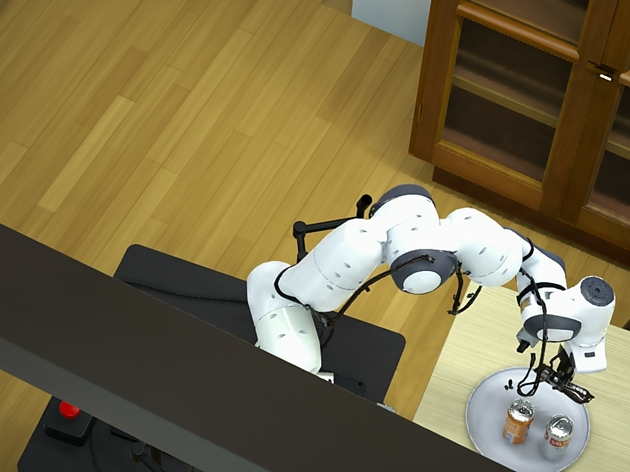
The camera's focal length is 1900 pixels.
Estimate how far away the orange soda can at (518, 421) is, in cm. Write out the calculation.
Real size ~ 5.7 cm
Edge pixels: (505, 417), (531, 425)
Size in the image = sqrt((531 - 505)**2 + (425 - 417)**2) = 27 px
Distance from the camera = focal length * real size / size in the image = 1900 * 5.7 / 27 = 401.1 cm
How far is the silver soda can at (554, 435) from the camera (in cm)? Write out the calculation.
Real size ~ 5.8 cm
Edge pixels: (543, 432), (570, 441)
Size in the image = sqrt((570 - 543)**2 + (441 - 432)**2) = 28 px
Distance from the camera = focal length * real size / size in the image = 1900 * 5.8 / 28 = 393.6 cm
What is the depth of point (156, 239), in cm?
512.4
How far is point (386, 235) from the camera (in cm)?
344.3
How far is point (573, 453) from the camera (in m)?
4.008
